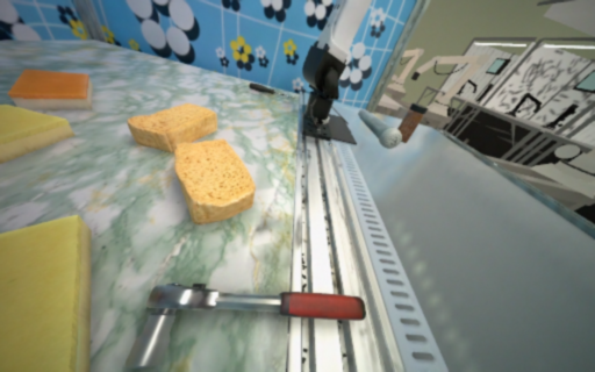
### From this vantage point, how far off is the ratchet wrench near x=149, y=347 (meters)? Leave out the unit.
0.093

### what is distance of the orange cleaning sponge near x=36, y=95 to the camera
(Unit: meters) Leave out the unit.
0.236

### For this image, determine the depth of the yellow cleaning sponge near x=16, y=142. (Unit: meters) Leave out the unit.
0.178

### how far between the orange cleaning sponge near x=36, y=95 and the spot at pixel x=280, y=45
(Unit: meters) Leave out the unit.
0.616

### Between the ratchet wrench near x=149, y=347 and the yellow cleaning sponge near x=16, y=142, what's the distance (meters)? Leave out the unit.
0.263

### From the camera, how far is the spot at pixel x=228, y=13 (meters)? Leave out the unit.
0.568

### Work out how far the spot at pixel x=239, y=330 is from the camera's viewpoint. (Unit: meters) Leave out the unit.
0.121

